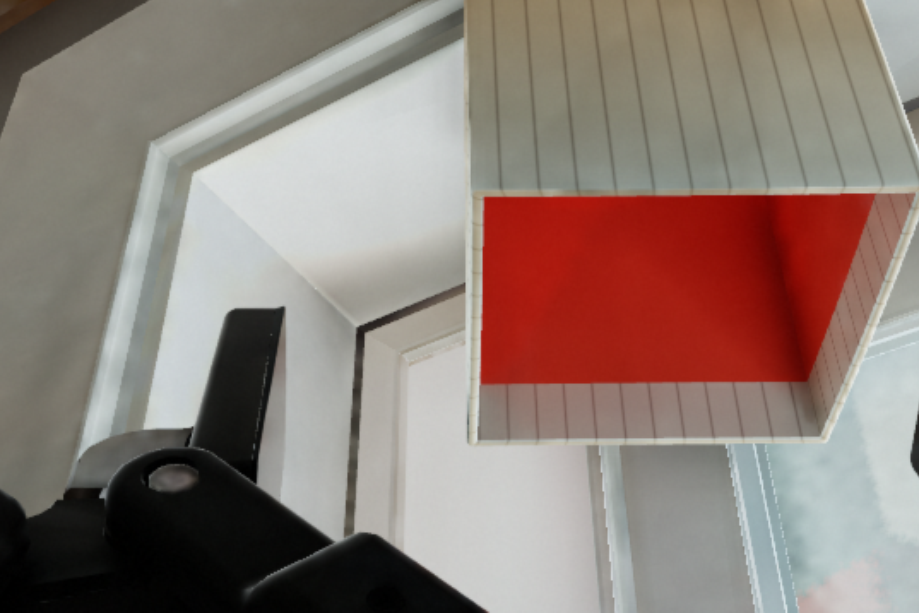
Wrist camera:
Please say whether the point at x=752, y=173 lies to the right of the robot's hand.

Yes

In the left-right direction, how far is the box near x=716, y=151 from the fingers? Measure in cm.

right: 2.3

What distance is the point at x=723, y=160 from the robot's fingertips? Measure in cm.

4.0

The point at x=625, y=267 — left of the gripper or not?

No

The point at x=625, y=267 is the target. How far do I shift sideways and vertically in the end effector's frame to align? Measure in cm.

right: 2.2, down: 3.1

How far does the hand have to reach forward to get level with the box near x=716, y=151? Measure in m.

0.030

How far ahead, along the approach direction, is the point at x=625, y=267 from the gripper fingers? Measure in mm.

91

